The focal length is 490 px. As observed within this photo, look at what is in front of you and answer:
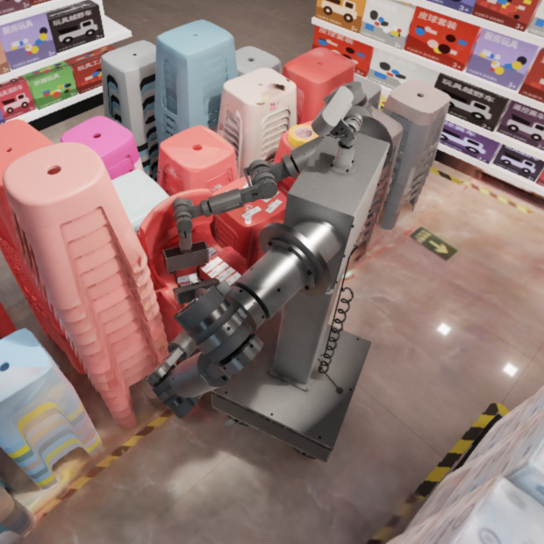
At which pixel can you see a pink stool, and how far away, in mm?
(84,221), 1350 mm

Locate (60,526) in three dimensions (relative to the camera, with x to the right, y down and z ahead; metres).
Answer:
(-0.864, 1.037, 2.006)

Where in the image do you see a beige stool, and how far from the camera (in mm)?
(246,94), 2202 mm

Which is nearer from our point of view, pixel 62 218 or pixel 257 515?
pixel 62 218

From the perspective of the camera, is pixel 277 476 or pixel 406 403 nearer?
pixel 277 476

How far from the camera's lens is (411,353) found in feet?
8.689

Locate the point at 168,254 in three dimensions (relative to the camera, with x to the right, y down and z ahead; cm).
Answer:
(-37.9, -6.7, 177.7)

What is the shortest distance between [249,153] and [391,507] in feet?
5.609

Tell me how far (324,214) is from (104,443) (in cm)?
165.4

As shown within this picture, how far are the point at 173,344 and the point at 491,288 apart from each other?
2222mm

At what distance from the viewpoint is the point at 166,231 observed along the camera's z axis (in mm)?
1921

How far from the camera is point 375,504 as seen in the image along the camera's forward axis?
2.163m

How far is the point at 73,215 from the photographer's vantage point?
1306 millimetres

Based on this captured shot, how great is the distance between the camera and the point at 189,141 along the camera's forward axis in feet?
7.367

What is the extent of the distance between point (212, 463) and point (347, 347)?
79.8 cm

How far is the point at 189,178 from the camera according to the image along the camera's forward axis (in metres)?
2.148

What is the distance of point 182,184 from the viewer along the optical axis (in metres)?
2.223

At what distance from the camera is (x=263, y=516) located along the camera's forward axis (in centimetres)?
209.6

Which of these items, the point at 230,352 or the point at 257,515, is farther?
the point at 257,515
